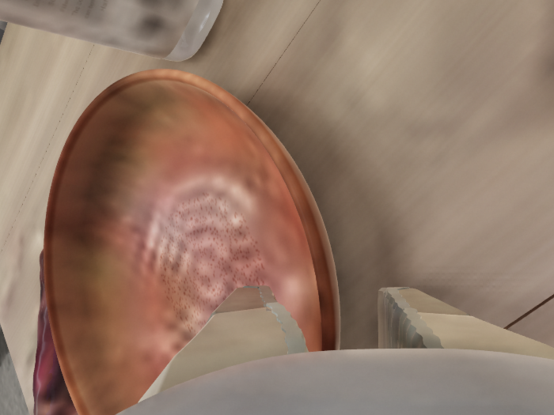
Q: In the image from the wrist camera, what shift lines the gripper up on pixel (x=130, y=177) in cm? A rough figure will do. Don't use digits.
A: left by twelve centimetres, up by five centimetres
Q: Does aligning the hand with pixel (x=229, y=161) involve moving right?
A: no
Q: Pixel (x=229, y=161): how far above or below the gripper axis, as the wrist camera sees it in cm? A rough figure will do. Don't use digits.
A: up by six centimetres
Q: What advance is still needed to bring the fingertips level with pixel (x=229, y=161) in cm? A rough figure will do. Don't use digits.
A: six centimetres
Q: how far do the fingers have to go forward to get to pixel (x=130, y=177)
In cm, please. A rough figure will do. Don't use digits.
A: ten centimetres
